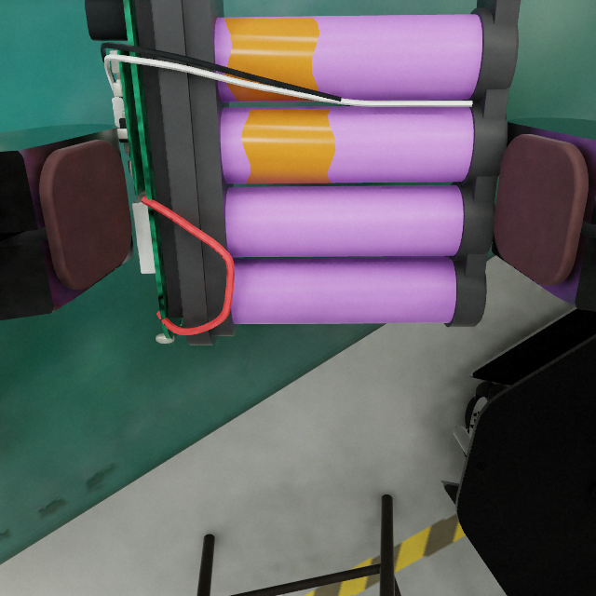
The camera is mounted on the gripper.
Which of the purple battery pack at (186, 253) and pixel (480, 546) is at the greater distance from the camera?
Pixel (480, 546).
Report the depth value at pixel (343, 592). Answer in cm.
106.9 centimeters.
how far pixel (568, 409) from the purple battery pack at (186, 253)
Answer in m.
0.731 meters.
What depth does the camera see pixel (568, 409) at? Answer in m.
0.741 meters.
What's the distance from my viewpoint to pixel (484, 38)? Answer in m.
0.125 meters.
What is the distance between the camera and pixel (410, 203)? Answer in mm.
143 millimeters.
